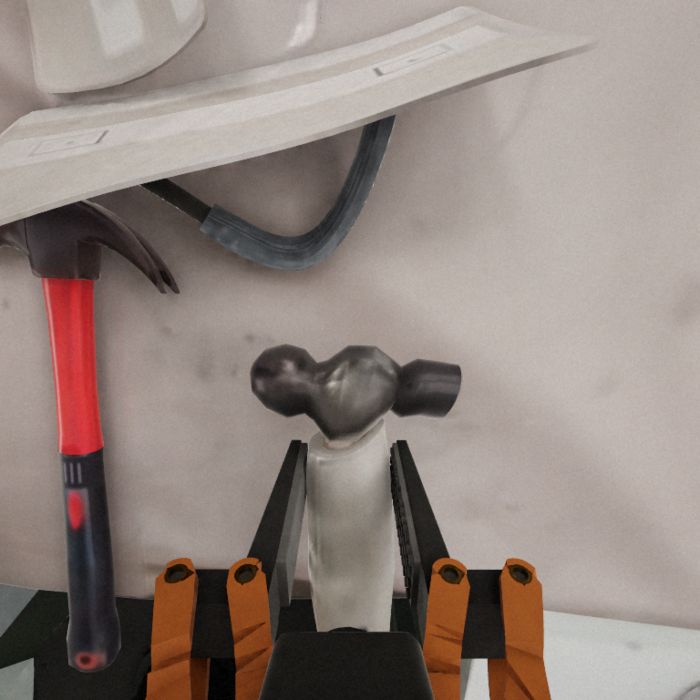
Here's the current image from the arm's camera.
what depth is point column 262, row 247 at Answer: 18.7 cm
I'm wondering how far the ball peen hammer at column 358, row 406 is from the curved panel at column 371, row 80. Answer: 13.1 cm
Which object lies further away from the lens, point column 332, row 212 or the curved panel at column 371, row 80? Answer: point column 332, row 212
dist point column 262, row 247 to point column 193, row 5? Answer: 9.4 cm
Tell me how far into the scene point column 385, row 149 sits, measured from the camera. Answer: 16.9 cm
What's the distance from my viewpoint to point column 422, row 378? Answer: 15.6 cm
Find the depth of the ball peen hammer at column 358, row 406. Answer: 14.9 cm
